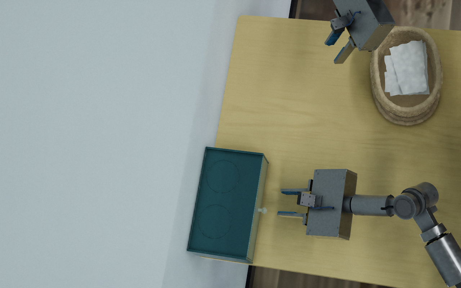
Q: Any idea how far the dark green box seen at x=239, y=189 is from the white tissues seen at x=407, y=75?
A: approx. 0.46 m
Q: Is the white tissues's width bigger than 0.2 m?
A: no
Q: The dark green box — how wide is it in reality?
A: approx. 0.16 m
